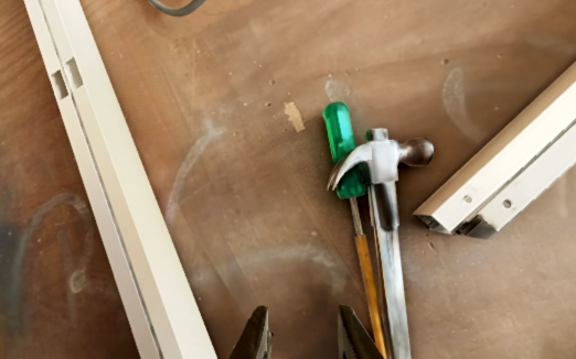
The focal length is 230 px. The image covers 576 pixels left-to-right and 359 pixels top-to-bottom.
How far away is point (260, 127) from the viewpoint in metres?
0.26

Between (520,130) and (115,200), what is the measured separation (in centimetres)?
35.3

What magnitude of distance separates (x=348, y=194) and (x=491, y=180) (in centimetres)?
10.4

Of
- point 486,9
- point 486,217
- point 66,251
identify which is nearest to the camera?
point 486,217

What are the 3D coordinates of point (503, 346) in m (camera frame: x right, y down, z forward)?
(0.181, 0.140, 0.189)

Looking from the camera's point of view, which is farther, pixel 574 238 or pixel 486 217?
pixel 574 238

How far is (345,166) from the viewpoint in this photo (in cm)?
18.9

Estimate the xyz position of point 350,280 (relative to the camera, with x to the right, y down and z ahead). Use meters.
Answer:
(0.060, 0.097, 0.218)

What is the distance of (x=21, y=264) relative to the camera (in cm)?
28.6

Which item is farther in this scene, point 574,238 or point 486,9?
point 486,9

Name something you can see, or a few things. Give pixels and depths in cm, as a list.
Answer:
- white metal profile (550, 110): 17.2 cm
- grey cord (183, 10): 26.9 cm
- long white profile (499, 204): 16.8 cm
- green screwdriver (352, 184): 20.6 cm

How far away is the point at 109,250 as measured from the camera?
0.721 feet

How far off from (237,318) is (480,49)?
358mm

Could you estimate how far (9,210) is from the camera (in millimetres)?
301

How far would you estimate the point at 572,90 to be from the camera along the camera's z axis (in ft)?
0.56

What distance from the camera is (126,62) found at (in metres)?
0.30

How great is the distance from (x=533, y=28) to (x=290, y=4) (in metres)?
0.24

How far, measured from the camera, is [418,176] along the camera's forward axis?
221mm
